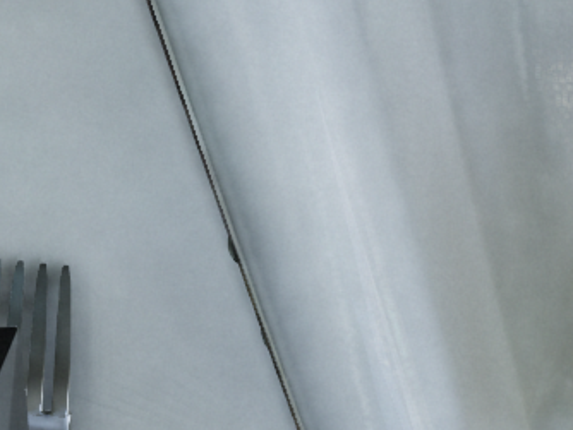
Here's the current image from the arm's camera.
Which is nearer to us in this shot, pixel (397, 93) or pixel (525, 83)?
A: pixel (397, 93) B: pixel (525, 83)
A
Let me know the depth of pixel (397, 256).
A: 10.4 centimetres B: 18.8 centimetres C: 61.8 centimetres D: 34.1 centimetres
D
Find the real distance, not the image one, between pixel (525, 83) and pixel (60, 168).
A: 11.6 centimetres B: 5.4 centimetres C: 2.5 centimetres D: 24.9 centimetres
D
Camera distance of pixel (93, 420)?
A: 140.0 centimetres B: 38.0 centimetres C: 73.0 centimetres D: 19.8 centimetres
B
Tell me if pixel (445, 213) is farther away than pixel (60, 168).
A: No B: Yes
B
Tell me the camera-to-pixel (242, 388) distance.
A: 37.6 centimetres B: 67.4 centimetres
A
